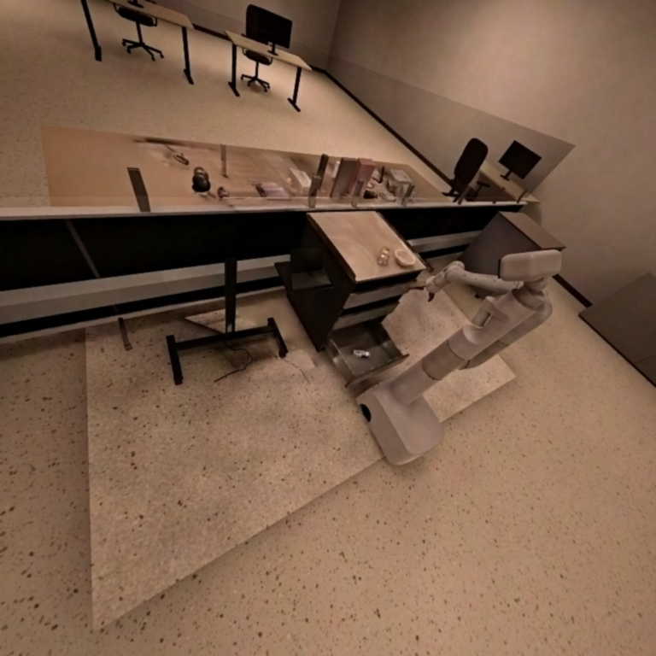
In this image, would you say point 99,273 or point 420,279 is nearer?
point 99,273

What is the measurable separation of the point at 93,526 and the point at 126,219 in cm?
143.8

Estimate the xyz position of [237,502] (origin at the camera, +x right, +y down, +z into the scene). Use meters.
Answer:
(-0.482, 0.934, 1.347)

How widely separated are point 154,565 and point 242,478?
46.7 centimetres

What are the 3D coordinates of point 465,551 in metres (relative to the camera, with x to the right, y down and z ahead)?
(0.847, 1.371, 1.546)

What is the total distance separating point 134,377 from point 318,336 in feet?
3.905

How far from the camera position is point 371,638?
1207 mm

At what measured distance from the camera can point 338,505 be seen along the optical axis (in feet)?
4.862

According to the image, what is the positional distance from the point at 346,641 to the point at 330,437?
892 millimetres

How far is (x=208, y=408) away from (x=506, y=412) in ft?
8.179

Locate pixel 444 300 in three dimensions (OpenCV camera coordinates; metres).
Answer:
(1.409, -0.336, 3.043)

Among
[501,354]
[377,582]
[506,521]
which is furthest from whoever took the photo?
[501,354]

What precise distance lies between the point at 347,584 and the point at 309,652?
0.914 ft

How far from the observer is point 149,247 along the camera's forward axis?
55.26 inches

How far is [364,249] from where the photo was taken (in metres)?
1.552

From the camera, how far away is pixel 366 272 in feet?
4.667

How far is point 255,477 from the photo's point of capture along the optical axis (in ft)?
4.707

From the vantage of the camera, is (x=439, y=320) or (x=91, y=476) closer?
(x=91, y=476)

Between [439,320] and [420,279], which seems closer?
[439,320]

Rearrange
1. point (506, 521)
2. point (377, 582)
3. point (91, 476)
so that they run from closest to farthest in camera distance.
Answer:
1. point (91, 476)
2. point (377, 582)
3. point (506, 521)

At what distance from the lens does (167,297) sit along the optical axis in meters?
1.740

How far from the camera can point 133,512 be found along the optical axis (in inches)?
47.55

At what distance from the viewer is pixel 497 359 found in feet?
8.872
